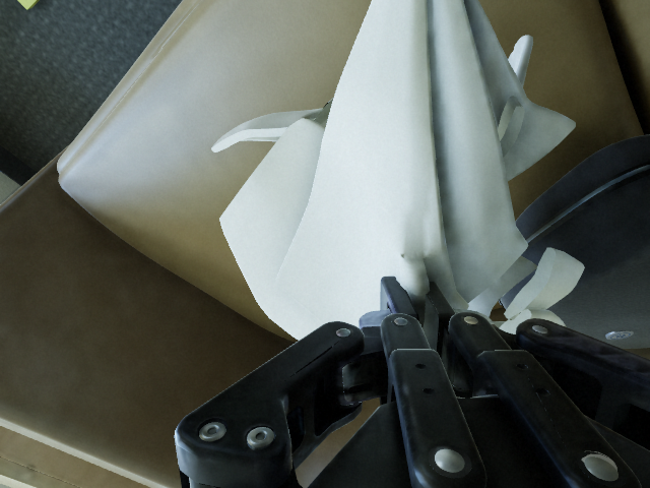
Does point (607, 306) fall at a range of less than 15 cm from the camera? -> No
If I'm looking through this camera, how far away is point (563, 408), in centimetres? Number only. -> 8.2
Range to point (626, 6), in centimetres? Number only. -> 27.2
Could you check if point (526, 62) is closer to the camera than 8 cm? -> No
